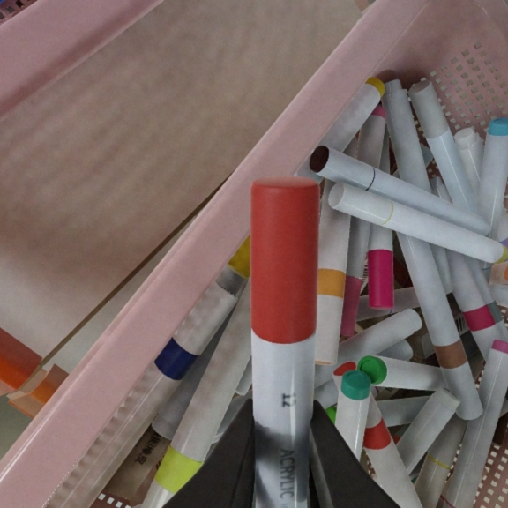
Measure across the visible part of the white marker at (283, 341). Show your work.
Physical span ≈ 1.3 cm
Endpoints: (251, 341), (315, 341)
Span in pixels = 315 - 251 = 64 px
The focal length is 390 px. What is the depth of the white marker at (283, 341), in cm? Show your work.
Distance from the camera = focal length · physical span / span in pixels = 390 · 1.3 / 64 = 7.9 cm
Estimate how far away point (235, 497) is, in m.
0.062
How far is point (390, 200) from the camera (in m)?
0.196
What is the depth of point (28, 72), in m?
0.107
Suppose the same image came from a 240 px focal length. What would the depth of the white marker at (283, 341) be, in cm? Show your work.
Distance from the camera = focal length · physical span / span in pixels = 240 · 1.3 / 64 = 4.9 cm
